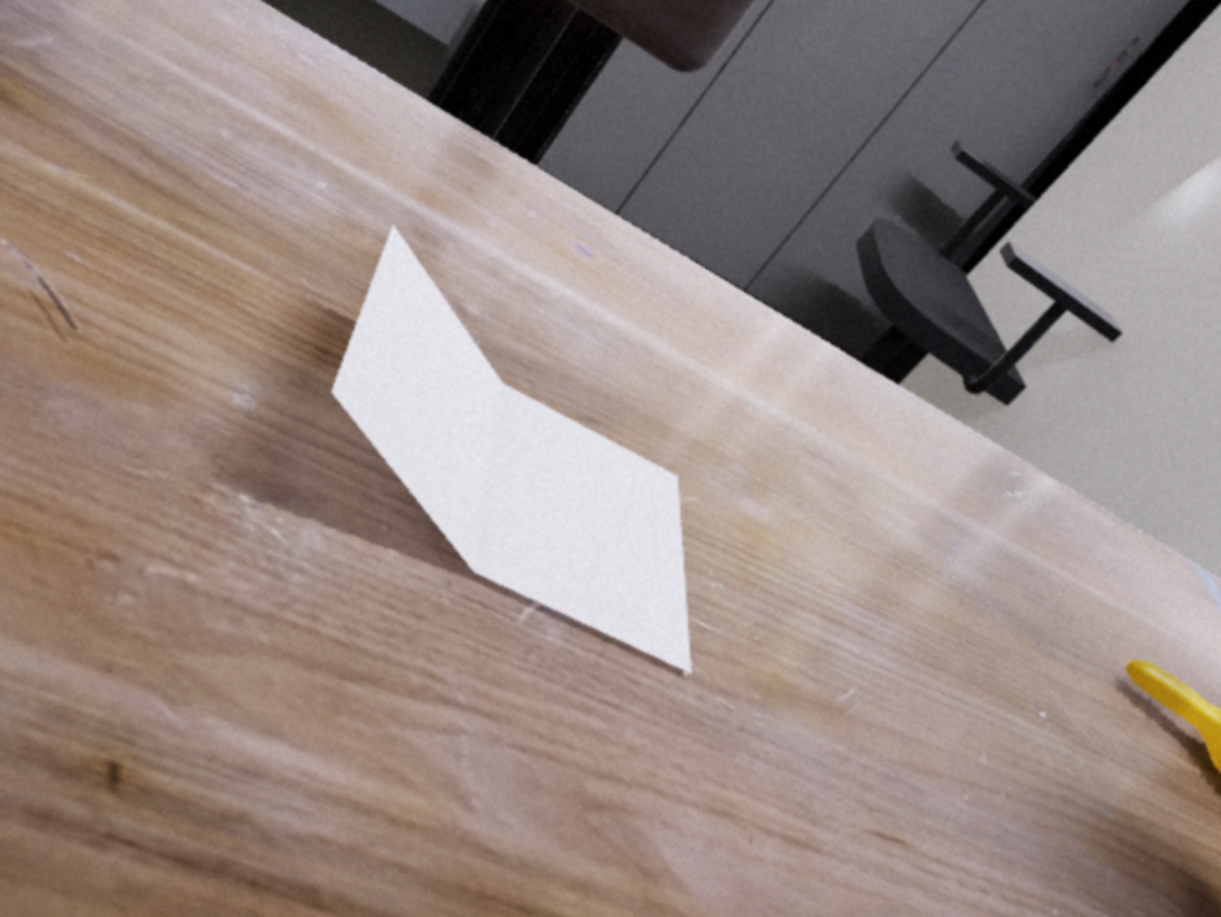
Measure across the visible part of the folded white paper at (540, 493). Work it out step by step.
Real span ≈ 14.8 cm
Edges: (354, 329), (687, 623)
Apparent span = √((687 − 354)² + (623 − 329)²) = 444 px
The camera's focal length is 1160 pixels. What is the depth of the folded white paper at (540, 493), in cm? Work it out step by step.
Depth = focal length × real span / apparent span = 1160 × 14.8 / 444 = 38.7 cm
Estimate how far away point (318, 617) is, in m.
0.302
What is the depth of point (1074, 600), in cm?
61.0
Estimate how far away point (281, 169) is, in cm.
45.5
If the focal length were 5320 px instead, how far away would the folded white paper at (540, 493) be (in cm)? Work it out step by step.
Depth = focal length × real span / apparent span = 5320 × 14.8 / 444 = 177.3 cm
